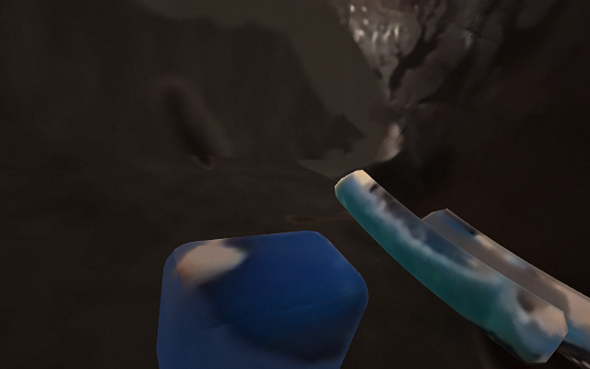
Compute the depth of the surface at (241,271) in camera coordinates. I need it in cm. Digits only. 7.6
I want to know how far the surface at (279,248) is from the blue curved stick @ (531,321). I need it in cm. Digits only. 10.6
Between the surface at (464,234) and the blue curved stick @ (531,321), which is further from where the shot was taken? surface at (464,234)
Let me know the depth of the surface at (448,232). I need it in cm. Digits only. 17.3
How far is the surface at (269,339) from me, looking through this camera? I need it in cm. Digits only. 7.0
